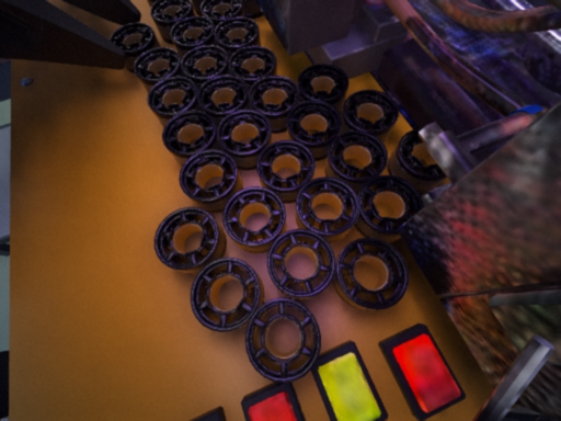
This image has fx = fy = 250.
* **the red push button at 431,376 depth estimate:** 84 millimeters
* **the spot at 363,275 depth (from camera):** 105 millimeters
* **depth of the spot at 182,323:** 102 millimeters
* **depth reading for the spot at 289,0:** 106 millimeters
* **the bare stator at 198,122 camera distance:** 122 millimeters
